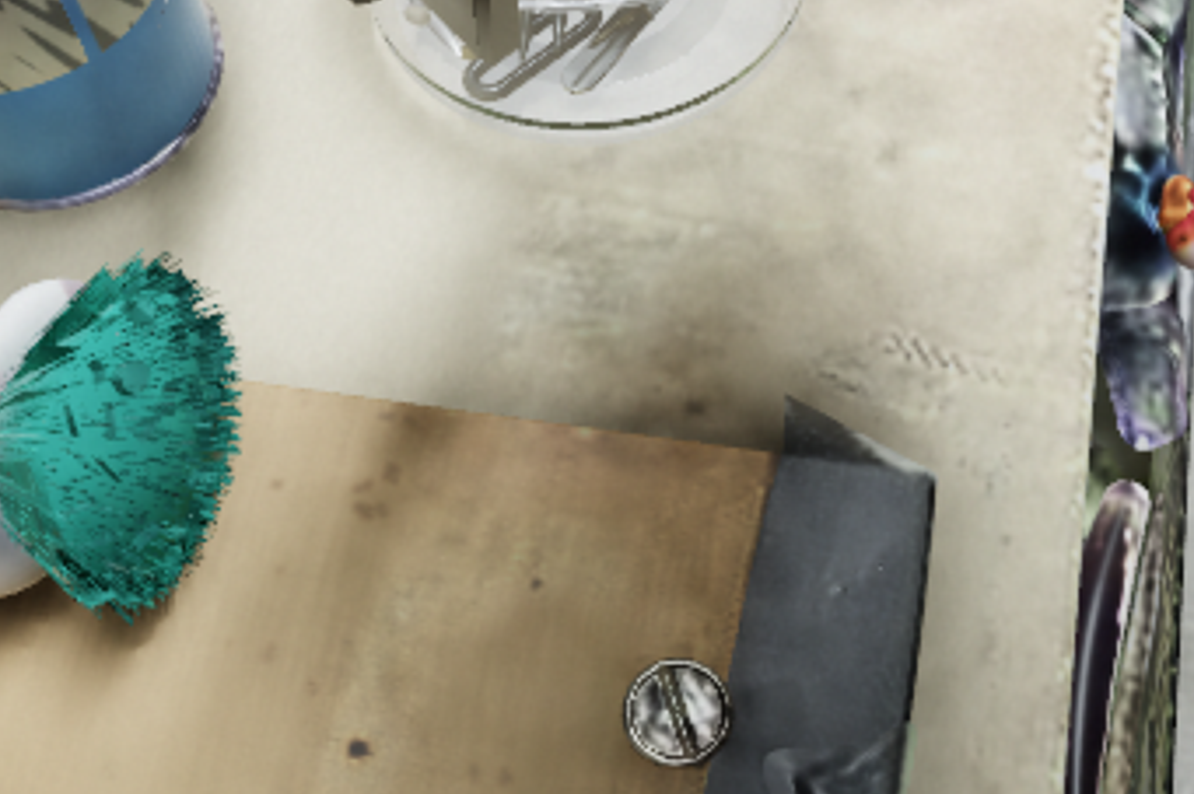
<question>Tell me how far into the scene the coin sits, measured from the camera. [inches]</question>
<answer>Estimated at 11.5 in.</answer>
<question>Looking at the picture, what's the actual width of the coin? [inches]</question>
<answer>Best guess: 0.7 in.</answer>
